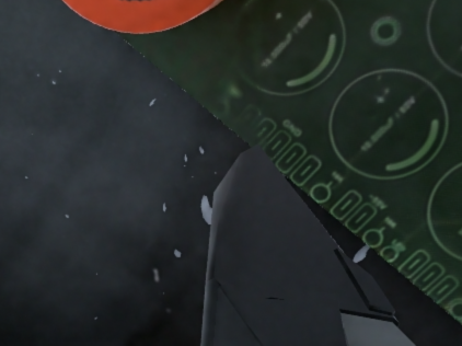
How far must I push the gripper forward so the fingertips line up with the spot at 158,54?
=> 10.0 cm
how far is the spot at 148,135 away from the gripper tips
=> 10.6 cm
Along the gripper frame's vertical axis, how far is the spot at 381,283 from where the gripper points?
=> 8.3 cm down
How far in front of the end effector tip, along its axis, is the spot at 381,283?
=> 7.3 cm
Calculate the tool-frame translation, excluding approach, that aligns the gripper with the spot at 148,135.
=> 0.4 cm right and 4.7 cm down
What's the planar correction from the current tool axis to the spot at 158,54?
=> 0.7 cm right and 2.4 cm down
